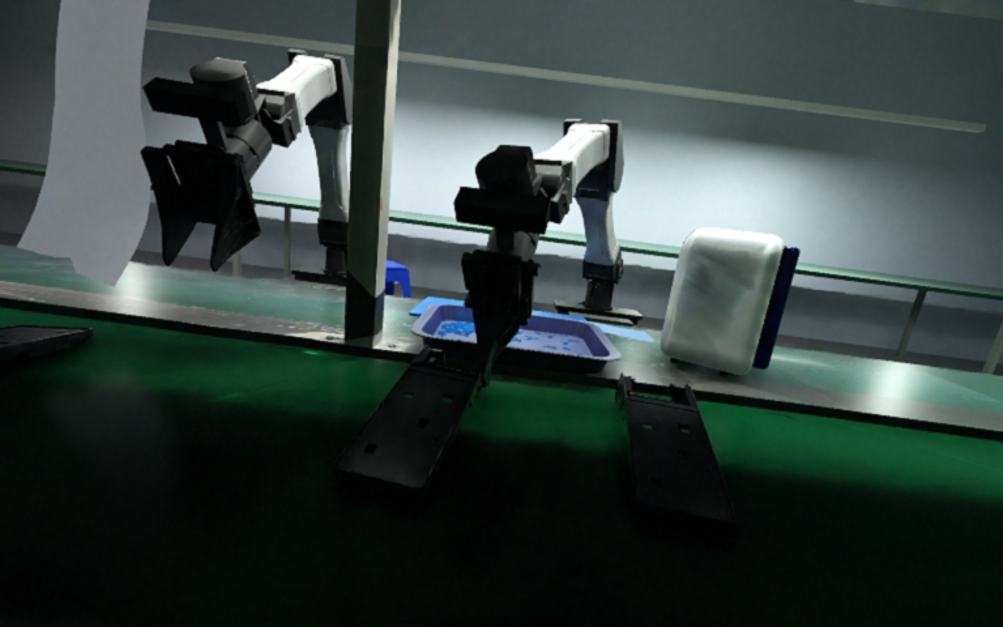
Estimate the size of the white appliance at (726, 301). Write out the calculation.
Physical size: about 19.9 cm
Edges: (709, 366), (745, 231)
Apparent size = sqrt((745 - 709)^2 + (366 - 231)^2) = 140 px
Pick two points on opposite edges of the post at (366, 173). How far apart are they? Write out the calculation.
Physical size: about 5.1 cm
Edges: (350, 173), (391, 174)
Apparent size = sqrt((391 - 350)^2 + (174 - 173)^2) = 41 px
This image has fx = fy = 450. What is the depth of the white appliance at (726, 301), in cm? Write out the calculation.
Distance from the camera = focal length * physical size / apparent size = 450 * 19.9 / 140 = 64.0 cm
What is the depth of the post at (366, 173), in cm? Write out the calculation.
Distance from the camera = focal length * physical size / apparent size = 450 * 5.1 / 41 = 56.0 cm
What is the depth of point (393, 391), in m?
0.438
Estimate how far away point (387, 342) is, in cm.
62.4
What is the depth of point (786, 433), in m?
0.535
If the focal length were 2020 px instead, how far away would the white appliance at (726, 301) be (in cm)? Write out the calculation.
Distance from the camera = focal length * physical size / apparent size = 2020 * 19.9 / 140 = 287.1 cm
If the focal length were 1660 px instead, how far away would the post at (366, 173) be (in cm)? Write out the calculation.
Distance from the camera = focal length * physical size / apparent size = 1660 * 5.1 / 41 = 206.5 cm
